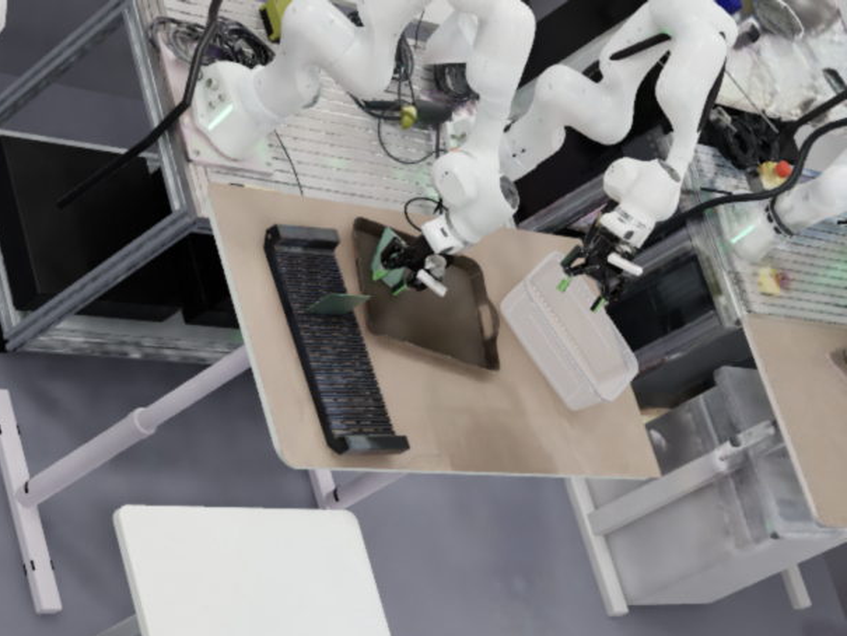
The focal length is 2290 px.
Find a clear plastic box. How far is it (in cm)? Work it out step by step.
Location: (535, 317)
Edges: (526, 276), (614, 399)
Size in pixels = √((614 − 526)² + (399 − 276)²) = 151 px
Real size ≈ 34.9 cm
Depth = focal length × real size ÷ size in pixels = 2290 × 34.9 ÷ 151 = 529.3 cm
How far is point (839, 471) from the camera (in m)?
5.97
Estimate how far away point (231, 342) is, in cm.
552.5
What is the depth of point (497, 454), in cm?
475.7
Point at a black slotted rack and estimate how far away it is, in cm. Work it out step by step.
Location: (315, 248)
Edges: (294, 225), (371, 455)
Size in pixels = √((371 − 294)² + (455 − 225)²) = 243 px
Real size ≈ 48.9 cm
Depth = focal length × real size ÷ size in pixels = 2290 × 48.9 ÷ 243 = 460.8 cm
